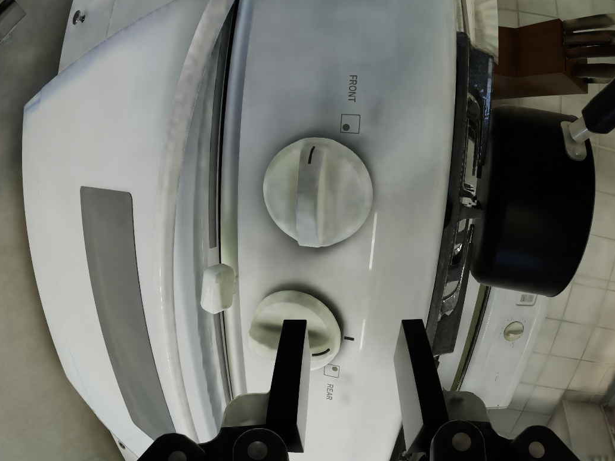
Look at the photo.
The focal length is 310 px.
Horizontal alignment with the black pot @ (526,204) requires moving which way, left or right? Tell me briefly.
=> Right, as far as I can tell.
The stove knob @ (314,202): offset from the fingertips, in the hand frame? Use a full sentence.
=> It's 0.015 m to the left, 0.022 m up and 0.056 m forward.
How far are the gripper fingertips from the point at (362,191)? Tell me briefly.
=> approx 0.076 m
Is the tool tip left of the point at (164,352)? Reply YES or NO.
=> NO
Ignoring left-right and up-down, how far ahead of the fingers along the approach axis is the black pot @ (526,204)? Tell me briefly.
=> About 0.112 m, forward only.
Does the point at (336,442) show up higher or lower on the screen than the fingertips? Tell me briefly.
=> In the picture, the point at (336,442) appears lower than the fingertips.
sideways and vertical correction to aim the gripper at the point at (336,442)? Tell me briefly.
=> Jog 0.006 m to the left and 0.161 m down.
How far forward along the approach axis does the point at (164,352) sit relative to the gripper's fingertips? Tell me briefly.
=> It's 0.045 m.
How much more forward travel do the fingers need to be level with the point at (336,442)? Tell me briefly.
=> 0.026 m from the fingertips.
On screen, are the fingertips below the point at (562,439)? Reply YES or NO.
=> NO.
